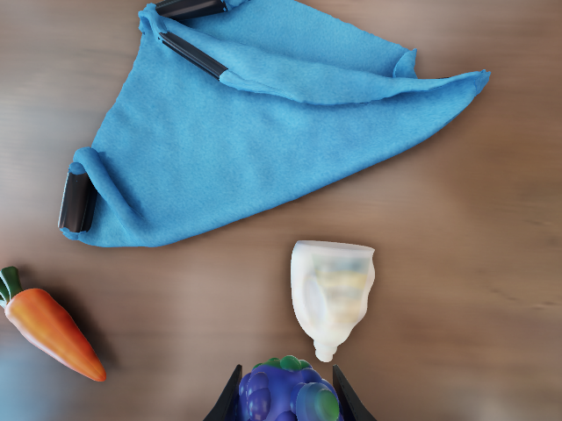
Depth of the blue cloth located at column 202, row 103 from the viewer? Roughly is fine. Answer: 15 centimetres.
Say the depth of the orange toy carrot located at column 75, row 351. Roughly is fine. Answer: 17 centimetres.
How distant is the surface at column 205, row 250 from the white bottle located at column 319, row 290? Roughly is fine. Answer: 10 centimetres.
The white bottle located at column 319, row 290 is how far from the camera? Roughly is fine. Answer: 16 centimetres.
need distance the orange toy carrot located at column 75, row 351 to the blue cloth located at column 202, row 103
Roughly is fine. Answer: 23 centimetres.
Give the depth of the surface at column 246, row 40 relative to the camera. Roughly is fine. Answer: 15 centimetres.
